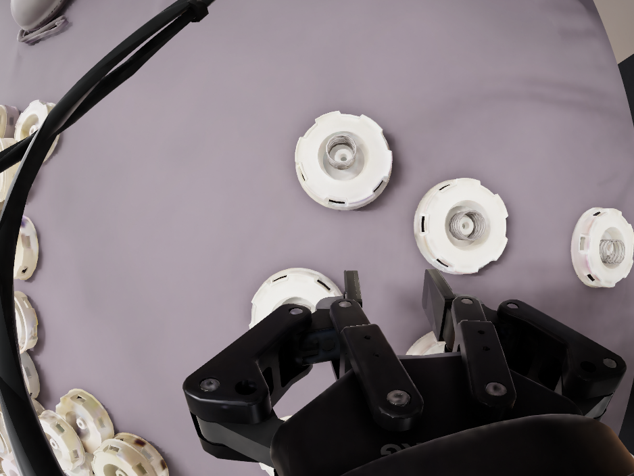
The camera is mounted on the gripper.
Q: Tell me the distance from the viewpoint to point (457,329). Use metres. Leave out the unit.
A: 0.105
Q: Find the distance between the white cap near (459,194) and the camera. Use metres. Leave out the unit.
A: 0.201
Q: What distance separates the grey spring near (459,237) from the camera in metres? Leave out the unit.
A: 0.203
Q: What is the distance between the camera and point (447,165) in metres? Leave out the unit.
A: 0.219
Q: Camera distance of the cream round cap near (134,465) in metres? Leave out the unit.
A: 0.205
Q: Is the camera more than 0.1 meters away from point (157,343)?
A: Yes.
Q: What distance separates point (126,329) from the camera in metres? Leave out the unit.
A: 0.238
